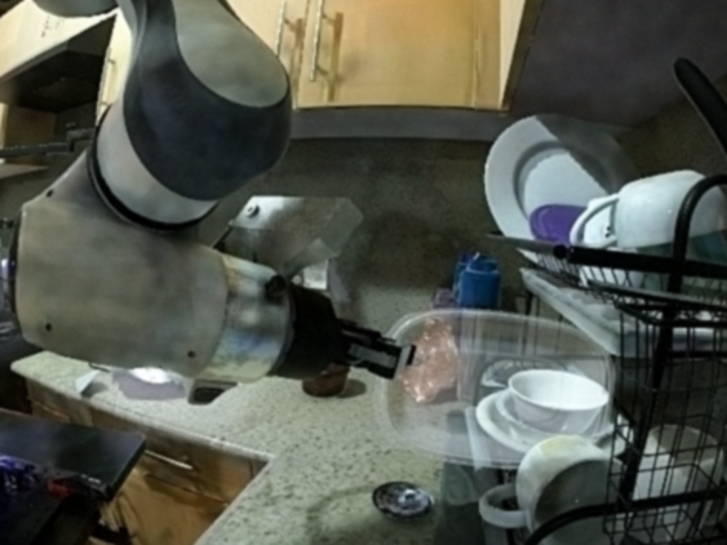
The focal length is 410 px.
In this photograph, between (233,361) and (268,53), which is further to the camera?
(233,361)

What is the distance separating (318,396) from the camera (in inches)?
30.65

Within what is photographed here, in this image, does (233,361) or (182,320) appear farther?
(233,361)

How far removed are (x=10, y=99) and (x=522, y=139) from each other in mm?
1789

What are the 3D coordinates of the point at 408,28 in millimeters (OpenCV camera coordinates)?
(83, -501, 746)

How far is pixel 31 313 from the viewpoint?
0.528ft

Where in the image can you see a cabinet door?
(387,40)

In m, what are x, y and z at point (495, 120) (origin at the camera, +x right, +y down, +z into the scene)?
(0.274, -0.326, 0.810)

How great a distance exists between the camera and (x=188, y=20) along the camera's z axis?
16.8 cm

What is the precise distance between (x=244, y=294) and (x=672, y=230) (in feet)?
0.954

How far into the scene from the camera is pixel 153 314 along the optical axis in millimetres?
201

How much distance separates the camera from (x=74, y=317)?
0.568 ft

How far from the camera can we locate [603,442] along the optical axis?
45.6 cm

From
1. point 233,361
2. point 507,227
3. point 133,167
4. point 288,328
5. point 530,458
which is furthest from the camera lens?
point 507,227

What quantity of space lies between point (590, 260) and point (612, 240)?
8.4cm

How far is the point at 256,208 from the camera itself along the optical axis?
325mm

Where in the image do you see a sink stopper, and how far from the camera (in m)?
[413, 505], 0.454 m

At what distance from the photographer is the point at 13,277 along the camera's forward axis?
0.509 feet

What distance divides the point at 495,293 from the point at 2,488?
92.7 cm
